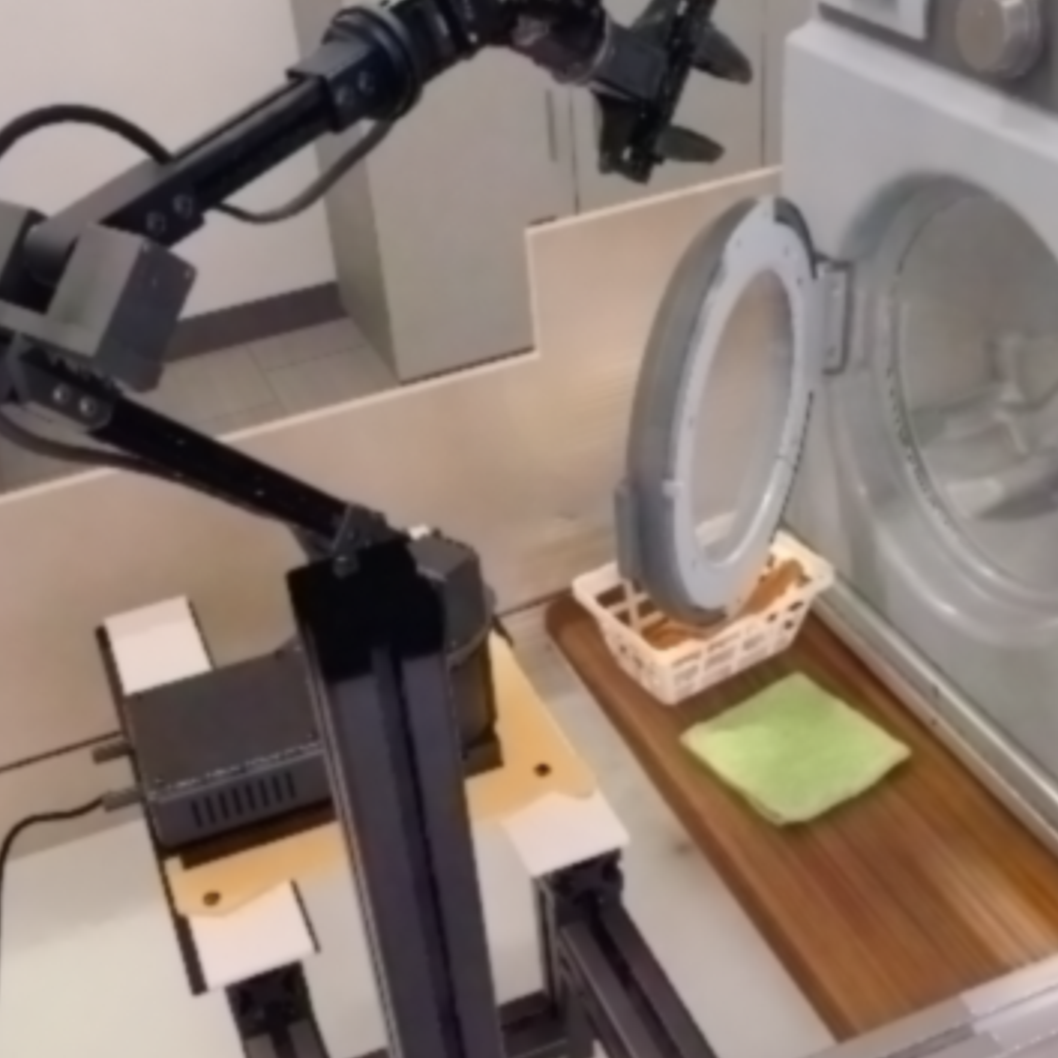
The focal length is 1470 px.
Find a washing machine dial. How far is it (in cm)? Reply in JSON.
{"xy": [984, 16], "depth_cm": 69.8}
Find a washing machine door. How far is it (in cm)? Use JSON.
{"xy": [678, 520], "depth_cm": 77.4}
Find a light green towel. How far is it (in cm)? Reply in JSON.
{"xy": [807, 747], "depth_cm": 91.5}
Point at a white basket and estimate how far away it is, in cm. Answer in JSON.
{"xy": [729, 660], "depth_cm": 97.8}
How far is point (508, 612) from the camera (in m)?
1.083
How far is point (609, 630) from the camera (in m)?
0.985
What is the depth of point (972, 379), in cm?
95.1
